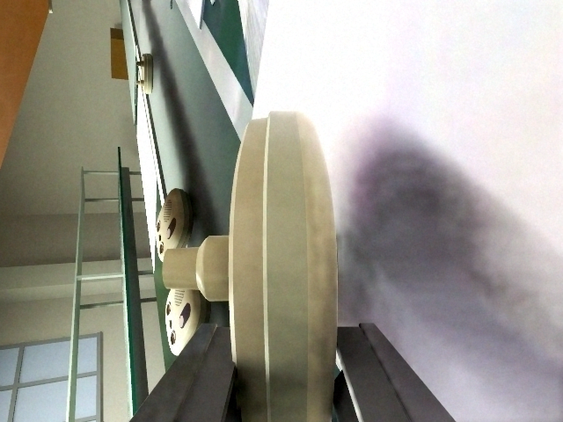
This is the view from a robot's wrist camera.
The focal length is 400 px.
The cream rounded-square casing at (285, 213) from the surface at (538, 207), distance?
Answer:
The direct distance between the cream rounded-square casing at (285, 213) and the surface at (538, 207) works out to 2.7 inches.
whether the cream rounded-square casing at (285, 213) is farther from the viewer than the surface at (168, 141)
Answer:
No
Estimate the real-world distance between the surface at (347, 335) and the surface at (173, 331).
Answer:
From the surface at (347, 335) to the surface at (173, 331) it is 19.0 inches.
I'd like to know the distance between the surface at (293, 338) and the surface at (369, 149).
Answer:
In the real scene, the surface at (293, 338) and the surface at (369, 149) are separated by 4.2 inches, point to point.
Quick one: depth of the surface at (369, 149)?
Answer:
The distance between the lens and the surface at (369, 149) is 6.6 inches.
